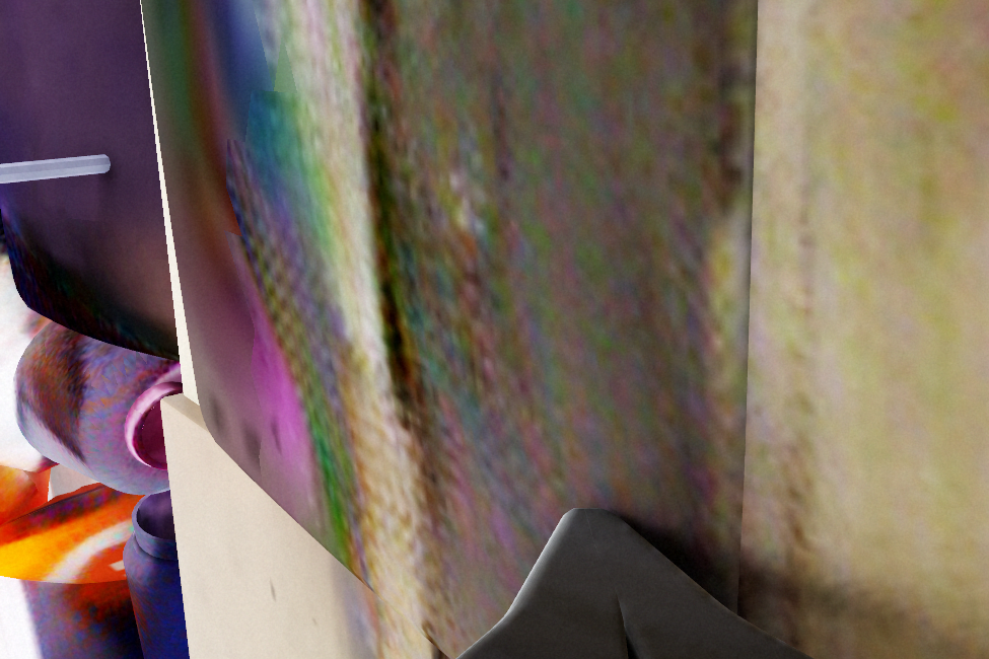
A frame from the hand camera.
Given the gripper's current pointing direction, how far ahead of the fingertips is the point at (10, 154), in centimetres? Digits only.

36

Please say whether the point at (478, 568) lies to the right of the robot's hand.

no

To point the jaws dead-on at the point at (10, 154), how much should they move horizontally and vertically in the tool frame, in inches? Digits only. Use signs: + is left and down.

(9, 2)

